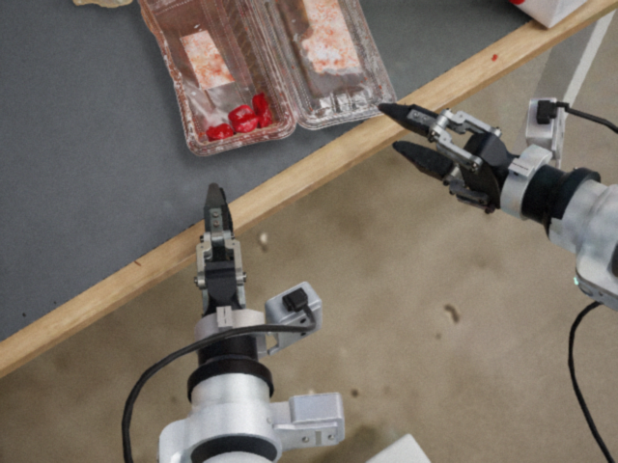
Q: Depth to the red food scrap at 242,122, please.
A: I'd say 1.22 m.
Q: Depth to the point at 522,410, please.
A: I'd say 1.92 m.
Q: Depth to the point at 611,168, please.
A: I'd say 2.08 m.
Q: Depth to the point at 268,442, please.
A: I'd say 1.00 m.
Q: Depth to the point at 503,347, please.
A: I'd say 1.96 m.
